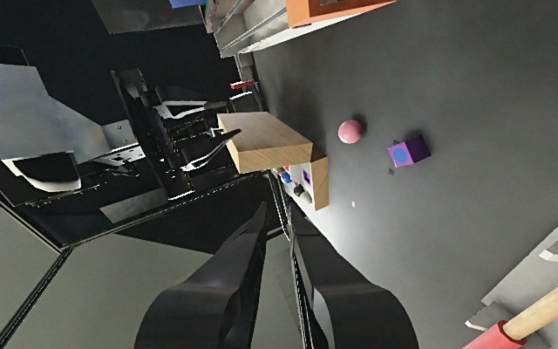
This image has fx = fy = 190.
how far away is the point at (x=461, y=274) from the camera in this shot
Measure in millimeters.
approximately 195 millimeters
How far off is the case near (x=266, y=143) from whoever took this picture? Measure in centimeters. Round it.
approximately 32 centimeters
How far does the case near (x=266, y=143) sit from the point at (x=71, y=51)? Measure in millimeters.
approximately 722 millimeters
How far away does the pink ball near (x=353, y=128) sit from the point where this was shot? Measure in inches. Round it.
approximately 9 inches
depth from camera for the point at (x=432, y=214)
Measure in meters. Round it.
approximately 0.20 meters
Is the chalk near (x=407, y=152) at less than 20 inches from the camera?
yes
